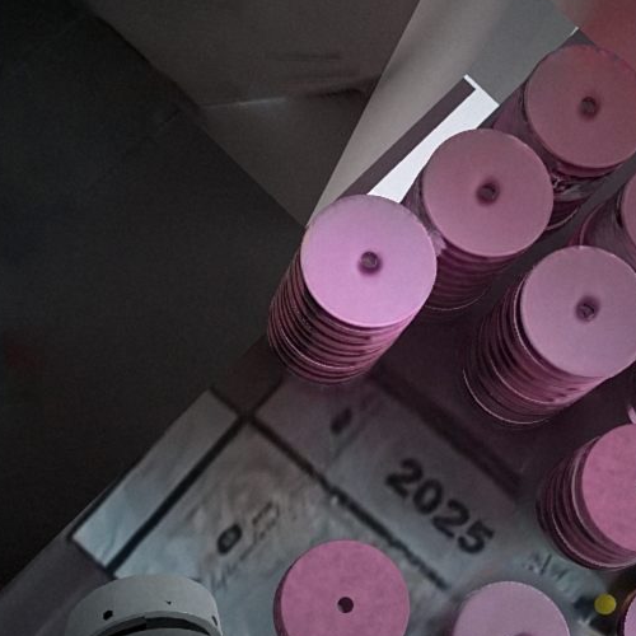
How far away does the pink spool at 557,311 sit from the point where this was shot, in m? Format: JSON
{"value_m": 1.02}
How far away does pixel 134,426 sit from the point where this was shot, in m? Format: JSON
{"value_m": 1.72}
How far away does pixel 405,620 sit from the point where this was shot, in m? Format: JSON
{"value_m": 1.07}
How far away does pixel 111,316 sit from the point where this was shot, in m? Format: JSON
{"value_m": 1.75}
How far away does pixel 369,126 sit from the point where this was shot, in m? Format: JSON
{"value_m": 1.60}
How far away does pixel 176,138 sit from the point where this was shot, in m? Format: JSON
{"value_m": 1.82}
